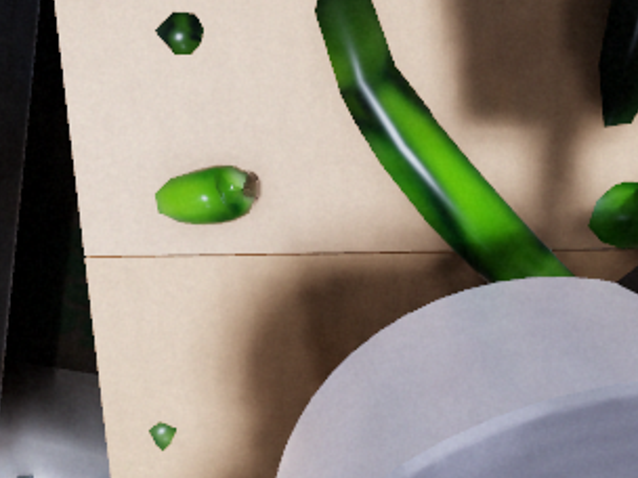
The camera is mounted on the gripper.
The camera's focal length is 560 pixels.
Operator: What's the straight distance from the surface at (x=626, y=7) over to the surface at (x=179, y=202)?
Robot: approximately 11.6 centimeters
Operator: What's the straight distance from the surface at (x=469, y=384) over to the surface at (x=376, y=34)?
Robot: approximately 9.8 centimeters
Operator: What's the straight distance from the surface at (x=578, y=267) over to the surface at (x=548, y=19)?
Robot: approximately 6.3 centimeters
